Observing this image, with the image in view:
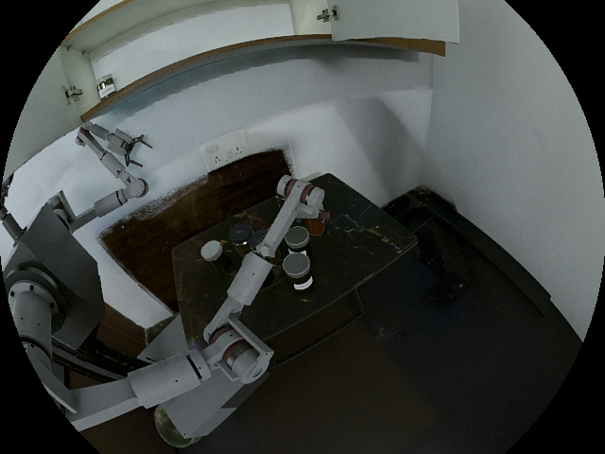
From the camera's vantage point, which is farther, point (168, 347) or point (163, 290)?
point (163, 290)

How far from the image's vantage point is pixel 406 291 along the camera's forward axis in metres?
1.31

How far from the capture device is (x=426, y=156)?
1769mm

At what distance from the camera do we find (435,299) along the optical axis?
1.21 metres

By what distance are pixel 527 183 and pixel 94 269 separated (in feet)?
8.02

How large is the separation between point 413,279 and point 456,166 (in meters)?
1.12

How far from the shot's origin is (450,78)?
1.10m

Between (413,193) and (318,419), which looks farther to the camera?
(413,193)

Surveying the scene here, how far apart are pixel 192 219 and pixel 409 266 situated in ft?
4.98

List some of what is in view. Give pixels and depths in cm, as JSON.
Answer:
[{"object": "white wall socket", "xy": [219, 147], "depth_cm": 86.9}]

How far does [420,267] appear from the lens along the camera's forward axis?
1420mm

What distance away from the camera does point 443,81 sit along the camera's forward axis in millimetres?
1168

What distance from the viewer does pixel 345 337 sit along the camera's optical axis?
1.17 m

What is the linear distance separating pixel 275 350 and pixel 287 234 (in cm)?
91.1

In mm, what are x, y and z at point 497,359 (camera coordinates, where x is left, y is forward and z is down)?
(-1320, 757, 898)

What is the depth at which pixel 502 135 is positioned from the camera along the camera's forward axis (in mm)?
955

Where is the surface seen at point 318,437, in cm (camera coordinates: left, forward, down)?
(-8.6, 73.3, 115.9)

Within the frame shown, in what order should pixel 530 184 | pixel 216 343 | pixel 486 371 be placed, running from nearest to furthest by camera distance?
pixel 216 343 → pixel 486 371 → pixel 530 184
